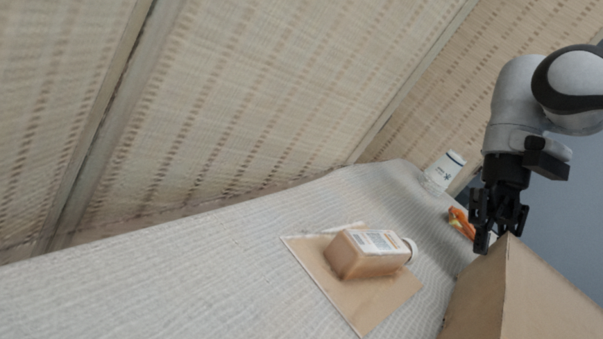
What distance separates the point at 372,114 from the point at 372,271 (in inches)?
13.41

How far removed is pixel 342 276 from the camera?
49.0 cm

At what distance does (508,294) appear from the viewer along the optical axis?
443 mm

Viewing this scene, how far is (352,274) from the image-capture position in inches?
19.52

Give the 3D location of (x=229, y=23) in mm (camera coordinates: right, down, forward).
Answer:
(-89, -181, 502)

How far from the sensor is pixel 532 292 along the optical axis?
491 mm

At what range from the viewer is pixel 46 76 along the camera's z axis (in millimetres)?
365

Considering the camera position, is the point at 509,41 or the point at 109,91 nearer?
the point at 109,91

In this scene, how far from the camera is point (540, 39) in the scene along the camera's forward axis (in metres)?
1.038

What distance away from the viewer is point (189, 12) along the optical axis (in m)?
0.468

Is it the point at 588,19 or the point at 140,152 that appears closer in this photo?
the point at 140,152

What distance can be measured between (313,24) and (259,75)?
0.103m

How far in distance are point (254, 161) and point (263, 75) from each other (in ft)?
0.541

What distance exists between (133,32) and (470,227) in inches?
30.93

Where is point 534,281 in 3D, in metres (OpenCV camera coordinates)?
(0.309, 0.148, 0.532)

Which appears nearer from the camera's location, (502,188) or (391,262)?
(391,262)

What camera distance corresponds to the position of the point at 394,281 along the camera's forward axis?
1.858 ft
